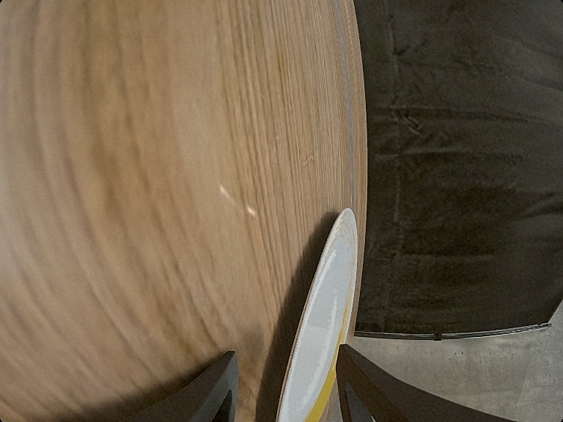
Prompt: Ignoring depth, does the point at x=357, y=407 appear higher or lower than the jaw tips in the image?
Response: lower

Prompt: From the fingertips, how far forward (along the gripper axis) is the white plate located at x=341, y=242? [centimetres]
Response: 14.7

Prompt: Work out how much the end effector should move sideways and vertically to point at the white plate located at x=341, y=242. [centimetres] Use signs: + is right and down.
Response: 5.5, -0.1

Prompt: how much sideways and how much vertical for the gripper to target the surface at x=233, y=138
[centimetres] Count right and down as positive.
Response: -1.8, -8.0

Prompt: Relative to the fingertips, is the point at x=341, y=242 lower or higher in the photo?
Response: higher

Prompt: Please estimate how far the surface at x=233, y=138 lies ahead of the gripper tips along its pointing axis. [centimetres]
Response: 0.9

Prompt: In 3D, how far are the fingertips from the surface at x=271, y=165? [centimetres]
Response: 7.9

